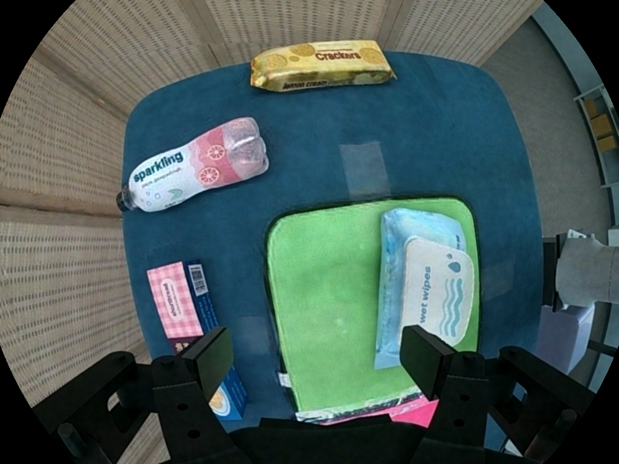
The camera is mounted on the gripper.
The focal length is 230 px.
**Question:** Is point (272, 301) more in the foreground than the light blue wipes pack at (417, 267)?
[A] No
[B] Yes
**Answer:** A

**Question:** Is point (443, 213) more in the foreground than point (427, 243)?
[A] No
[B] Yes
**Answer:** A

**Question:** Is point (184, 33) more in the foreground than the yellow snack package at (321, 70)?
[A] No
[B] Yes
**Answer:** A

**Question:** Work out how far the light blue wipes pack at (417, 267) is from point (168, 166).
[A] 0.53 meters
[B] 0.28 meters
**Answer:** B

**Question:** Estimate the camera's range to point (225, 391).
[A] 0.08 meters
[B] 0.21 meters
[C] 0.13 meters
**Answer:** B

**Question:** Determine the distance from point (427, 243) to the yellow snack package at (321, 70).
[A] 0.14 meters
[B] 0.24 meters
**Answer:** B

